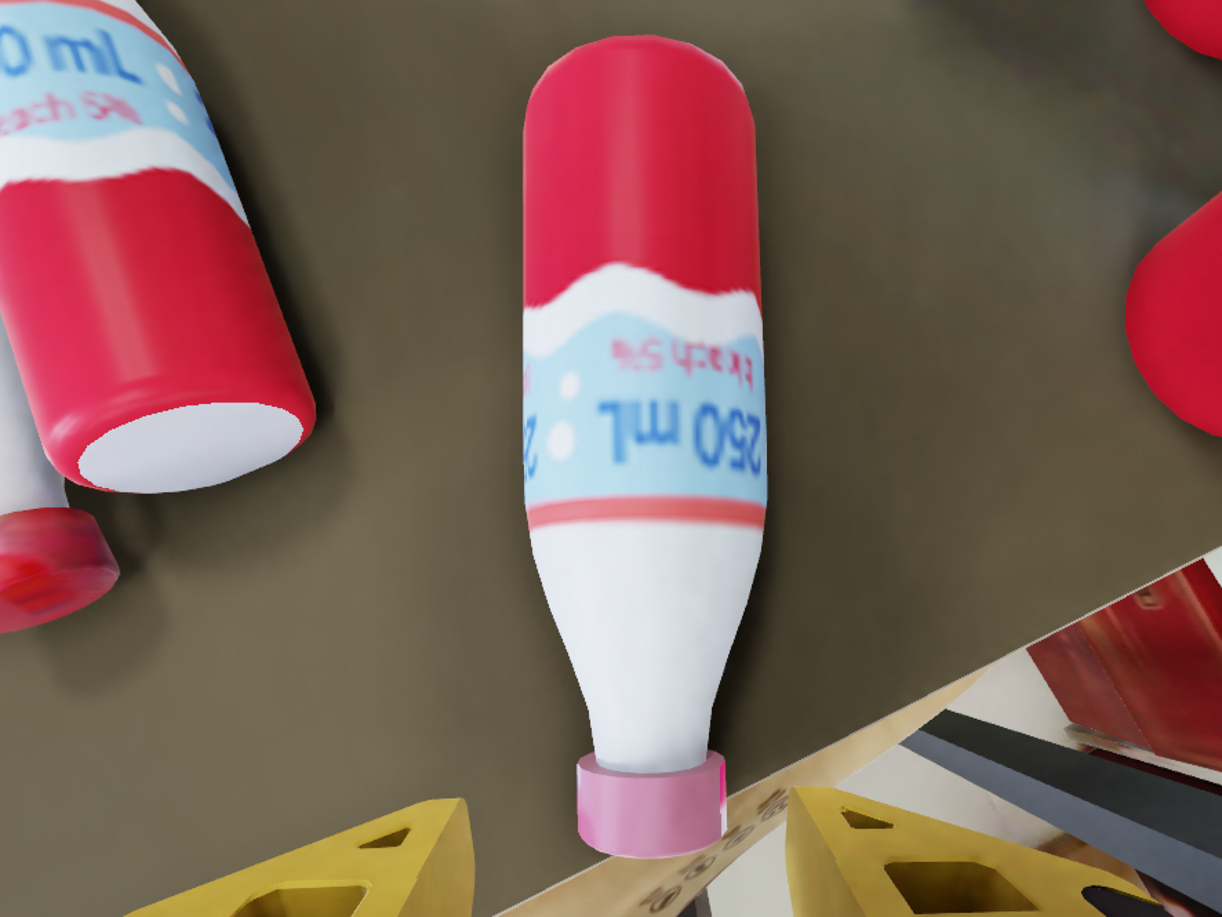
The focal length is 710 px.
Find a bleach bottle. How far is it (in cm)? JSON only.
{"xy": [624, 548], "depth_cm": 11.2}
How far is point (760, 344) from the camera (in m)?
0.131
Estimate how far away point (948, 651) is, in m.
0.147
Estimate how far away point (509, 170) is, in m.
0.161
